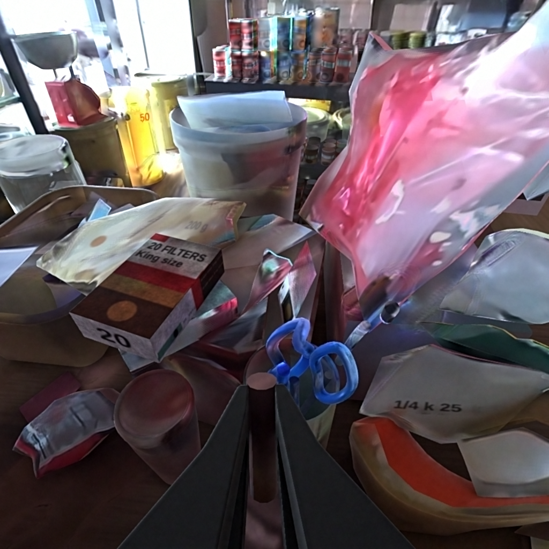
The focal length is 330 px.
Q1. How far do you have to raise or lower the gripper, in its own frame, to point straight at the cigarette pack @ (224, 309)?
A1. 1.7 inches down

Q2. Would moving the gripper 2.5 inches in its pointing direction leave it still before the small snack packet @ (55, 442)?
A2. yes

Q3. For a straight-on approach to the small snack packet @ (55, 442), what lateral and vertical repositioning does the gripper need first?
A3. 7.1 inches to the left, 6.7 inches down

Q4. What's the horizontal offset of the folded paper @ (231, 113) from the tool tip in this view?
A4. 1.3 inches to the left

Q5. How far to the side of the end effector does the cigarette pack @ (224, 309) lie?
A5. 1.1 inches to the left

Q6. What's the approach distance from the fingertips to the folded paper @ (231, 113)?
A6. 14.7 inches

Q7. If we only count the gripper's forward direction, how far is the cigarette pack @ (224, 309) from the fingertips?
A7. 4.9 inches

